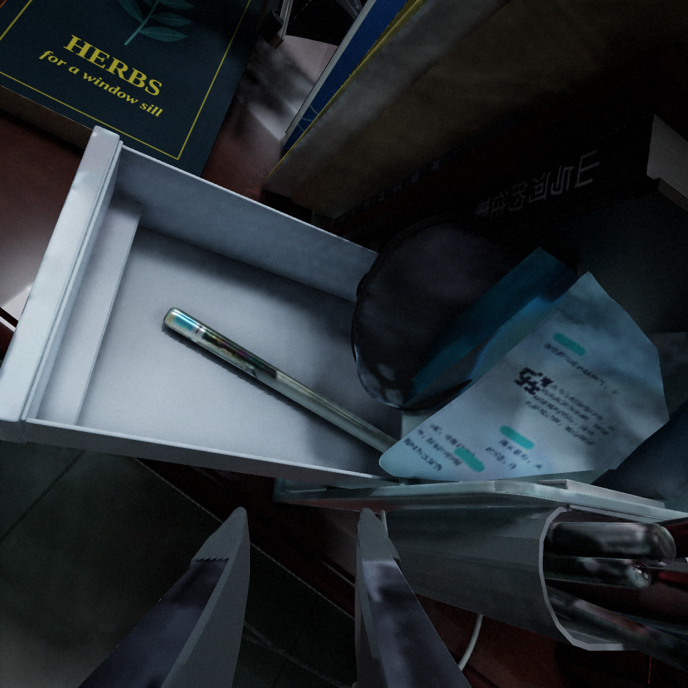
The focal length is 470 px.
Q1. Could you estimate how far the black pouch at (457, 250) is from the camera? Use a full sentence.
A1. The estimated depth of the black pouch at (457, 250) from the camera is 20.5 centimetres.

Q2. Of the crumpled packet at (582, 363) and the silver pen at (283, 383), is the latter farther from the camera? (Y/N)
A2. Y

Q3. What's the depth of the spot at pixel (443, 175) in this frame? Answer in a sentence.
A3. The distance between the camera and the spot at pixel (443, 175) comes out to 22.3 centimetres.

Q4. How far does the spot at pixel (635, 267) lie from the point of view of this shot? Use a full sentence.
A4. In this image, the depth of the spot at pixel (635, 267) is roughly 20.5 centimetres.

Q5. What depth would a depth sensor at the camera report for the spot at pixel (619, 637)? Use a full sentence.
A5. From the lens, the spot at pixel (619, 637) is about 14.9 centimetres away.

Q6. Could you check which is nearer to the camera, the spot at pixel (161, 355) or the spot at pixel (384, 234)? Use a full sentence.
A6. Of the two, the spot at pixel (161, 355) and the spot at pixel (384, 234), the one nearest the camera is the spot at pixel (161, 355).

